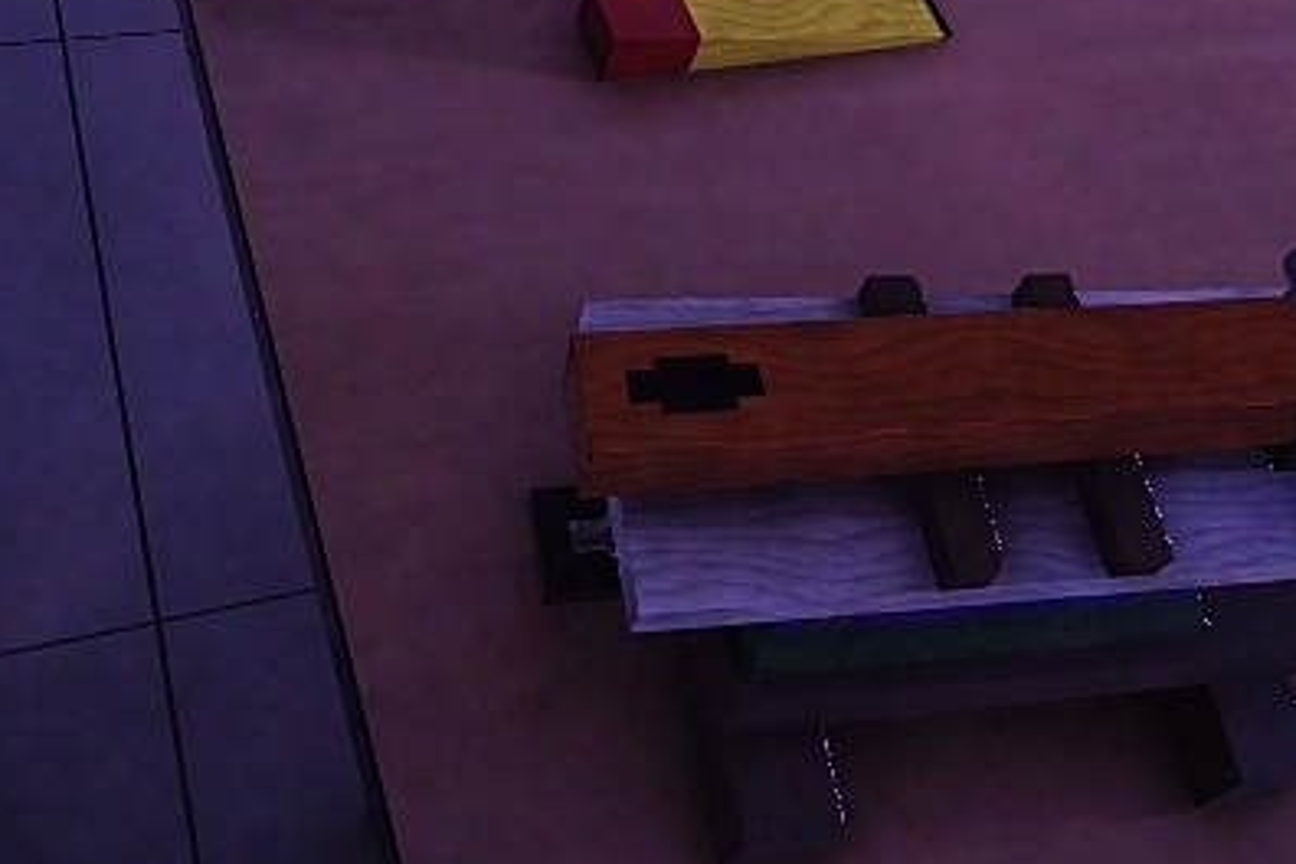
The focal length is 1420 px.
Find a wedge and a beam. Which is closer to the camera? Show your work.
Wedge: pixel (639, 31), depth ≈ 43.5 cm
Beam: pixel (1071, 368), depth ≈ 28.7 cm
Comparison: 28.7 < 43.5
Answer: beam
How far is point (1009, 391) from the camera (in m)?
0.281
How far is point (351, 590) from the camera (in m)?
0.342
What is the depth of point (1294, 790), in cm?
36.8
